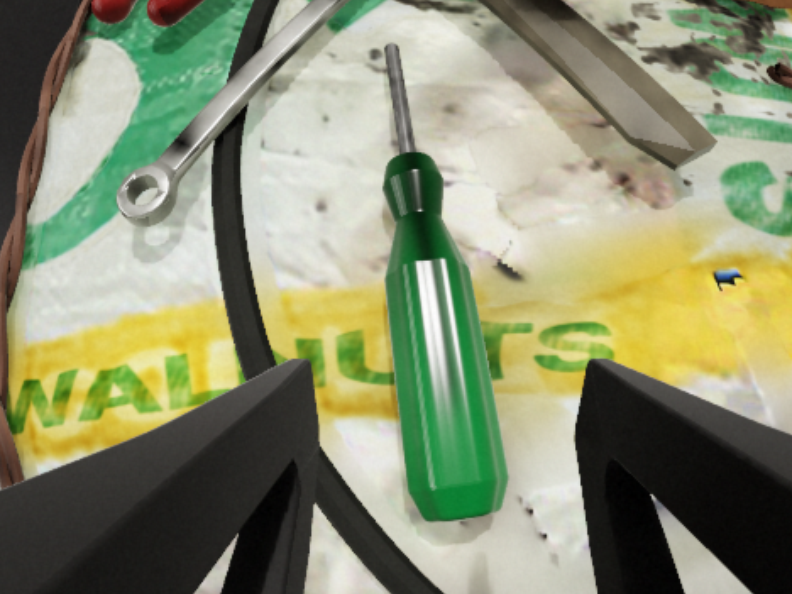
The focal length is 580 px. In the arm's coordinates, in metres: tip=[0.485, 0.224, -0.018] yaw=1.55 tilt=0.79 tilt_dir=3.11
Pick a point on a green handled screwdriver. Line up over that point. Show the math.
Green handled screwdriver: pixel (442, 462)
Where the gripper would land: (436, 433)
Error right in the image ≈ 0.001 m
Error up in the image ≈ -0.007 m
Image right, in the arm's axes = (cos(yaw), sin(yaw)) = (cos(1.55), sin(1.55)) = (0.021, 1.000)
Image up, in the arm's axes = (-sin(yaw), cos(yaw)) = (-1.000, 0.021)
Move = error right × image right + error up × image up = 0.001 × (0.021, 1.000) + (-0.007) × (-1.000, 0.021) = (0.007, 0.001) m
New position = tip + move = (0.485, 0.224) + (0.007, 0.001) = (0.492, 0.225) m
Length of the move = √(0.007² + 0.001²) = 0.007 m
Lined up before the move (within 0.02 m)? 0.007 < 0.02, so yes
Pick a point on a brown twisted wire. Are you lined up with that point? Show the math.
Brown twisted wire: pixel (53, 85)
Where the gripper would land: (436, 433)
Error right in the image ≈ -0.150 m
Error up in the image ≈ 0.129 m
Image right, in the arm's axes = (cos(yaw), sin(yaw)) = (cos(1.55), sin(1.55)) = (0.021, 1.000)
Image up, in the arm's axes = (-sin(yaw), cos(yaw)) = (-1.000, 0.021)
Move = error right × image right + error up × image up = -0.150 × (0.021, 1.000) + 0.129 × (-1.000, 0.021) = (-0.132, -0.147) m
New position = tip + move = (0.485, 0.224) + (-0.132, -0.147) = (0.353, 0.077) m
Length of the move = √((-0.132)² + (-0.147)²) = 0.198 m
Lined up (within 0.02 m)? 0.198 ≥ 0.02, so no
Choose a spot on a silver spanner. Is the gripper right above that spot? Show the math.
Silver spanner: pixel (225, 110)
Where the gripper would land: (436, 433)
Error right in the image ≈ -0.065 m
Error up in the image ≈ 0.097 m
Image right, in the arm's axes = (cos(yaw), sin(yaw)) = (cos(1.55), sin(1.55)) = (0.021, 1.000)
Image up, in the arm's axes = (-sin(yaw), cos(yaw)) = (-1.000, 0.021)
Move = error right × image right + error up × image up = -0.065 × (0.021, 1.000) + 0.097 × (-1.000, 0.021) = (-0.098, -0.063) m
New position = tip + move = (0.485, 0.224) + (-0.098, -0.063) = (0.387, 0.161) m
Length of the move = √((-0.098)² + (-0.063)²) = 0.117 m
Lined up (within 0.02 m)? 0.117 ≥ 0.02, so no
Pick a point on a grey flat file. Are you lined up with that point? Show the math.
Grey flat file: pixel (567, 55)
Where the gripper would land: (436, 433)
Error right in the image ≈ 0.043 m
Error up in the image ≈ 0.116 m
Image right, in the arm's axes = (cos(yaw), sin(yaw)) = (cos(1.55), sin(1.55)) = (0.021, 1.000)
Image up, in the arm's axes = (-sin(yaw), cos(yaw)) = (-1.000, 0.021)
Move = error right × image right + error up × image up = 0.043 × (0.021, 1.000) + 0.116 × (-1.000, 0.021) = (-0.115, 0.045) m
New position = tip + move = (0.485, 0.224) + (-0.115, 0.045) = (0.370, 0.269) m
Length of the move = √((-0.115)² + 0.045²) = 0.123 m
Lined up (within 0.02 m)? 0.123 ≥ 0.02, so no
